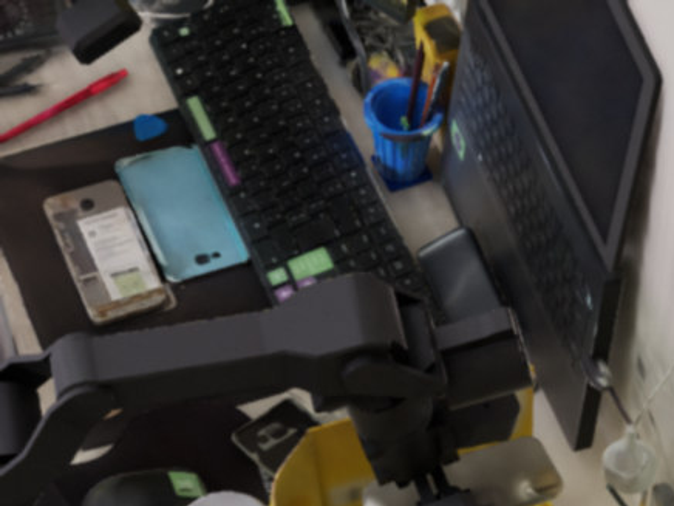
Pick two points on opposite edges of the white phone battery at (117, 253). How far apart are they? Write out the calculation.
True span ≈ 4.2 cm
Edge pixels: (95, 263), (139, 244)
Apparent span = √((139 - 95)² + (263 - 244)²) = 48 px
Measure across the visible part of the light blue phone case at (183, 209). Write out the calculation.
True span ≈ 7.5 cm
Edge pixels: (143, 229), (219, 193)
Apparent span = √((219 - 143)² + (229 - 193)²) = 84 px
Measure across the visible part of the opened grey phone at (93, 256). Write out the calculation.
True span ≈ 6.9 cm
Edge pixels: (68, 267), (141, 237)
Apparent span = √((141 - 68)² + (267 - 237)²) = 79 px
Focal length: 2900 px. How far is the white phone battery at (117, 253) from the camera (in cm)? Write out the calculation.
Distance = focal length × true span / apparent span = 2900 × 4.2 / 48 = 253.8 cm
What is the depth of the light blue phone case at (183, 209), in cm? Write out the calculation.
Distance = focal length × true span / apparent span = 2900 × 7.5 / 84 = 258.9 cm
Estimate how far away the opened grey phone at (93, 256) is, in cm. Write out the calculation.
Distance = focal length × true span / apparent span = 2900 × 6.9 / 79 = 253.3 cm
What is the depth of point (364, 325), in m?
1.905
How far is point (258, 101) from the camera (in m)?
2.582
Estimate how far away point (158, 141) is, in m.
2.586
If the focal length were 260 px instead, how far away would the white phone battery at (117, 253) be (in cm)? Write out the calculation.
Distance = focal length × true span / apparent span = 260 × 4.2 / 48 = 22.8 cm
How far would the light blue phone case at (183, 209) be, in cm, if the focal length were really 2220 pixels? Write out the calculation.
Distance = focal length × true span / apparent span = 2220 × 7.5 / 84 = 198.2 cm
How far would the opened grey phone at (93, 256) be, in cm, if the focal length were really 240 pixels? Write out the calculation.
Distance = focal length × true span / apparent span = 240 × 6.9 / 79 = 21.0 cm
